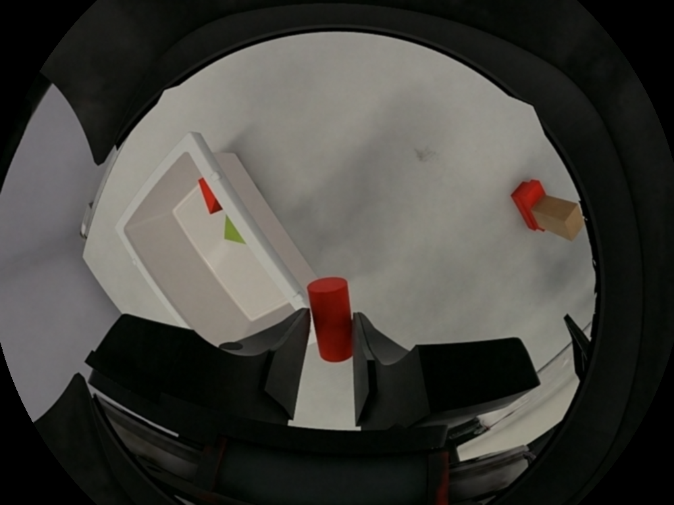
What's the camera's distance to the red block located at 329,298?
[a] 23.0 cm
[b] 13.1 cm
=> b
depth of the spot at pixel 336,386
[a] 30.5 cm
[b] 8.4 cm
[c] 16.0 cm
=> a
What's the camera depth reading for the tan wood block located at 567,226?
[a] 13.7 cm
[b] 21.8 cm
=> a
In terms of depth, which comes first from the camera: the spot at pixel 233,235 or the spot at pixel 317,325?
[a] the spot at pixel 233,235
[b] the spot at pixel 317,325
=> b
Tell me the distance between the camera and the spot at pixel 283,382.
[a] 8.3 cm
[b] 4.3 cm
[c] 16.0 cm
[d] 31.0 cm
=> a
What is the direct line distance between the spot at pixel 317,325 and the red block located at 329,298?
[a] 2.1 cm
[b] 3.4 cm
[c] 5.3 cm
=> a
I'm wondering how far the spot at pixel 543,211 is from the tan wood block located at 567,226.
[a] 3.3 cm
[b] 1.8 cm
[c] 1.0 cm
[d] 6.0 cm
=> a
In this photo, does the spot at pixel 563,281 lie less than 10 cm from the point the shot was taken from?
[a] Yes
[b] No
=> b
